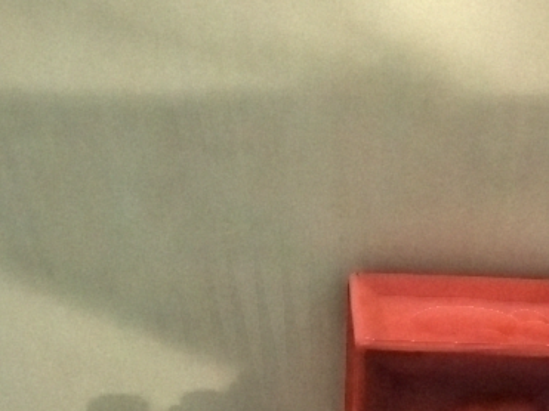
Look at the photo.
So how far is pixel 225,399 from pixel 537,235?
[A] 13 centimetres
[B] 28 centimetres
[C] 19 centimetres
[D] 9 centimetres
[D] 9 centimetres
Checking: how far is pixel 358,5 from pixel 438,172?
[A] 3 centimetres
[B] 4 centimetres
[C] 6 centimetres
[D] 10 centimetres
[B] 4 centimetres
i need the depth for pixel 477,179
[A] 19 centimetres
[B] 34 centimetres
[A] 19 centimetres
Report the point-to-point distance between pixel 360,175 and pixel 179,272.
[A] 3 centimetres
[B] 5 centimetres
[B] 5 centimetres
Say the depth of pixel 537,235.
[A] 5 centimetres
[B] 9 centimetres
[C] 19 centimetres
[C] 19 centimetres
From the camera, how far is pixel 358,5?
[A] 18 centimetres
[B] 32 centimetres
[A] 18 centimetres
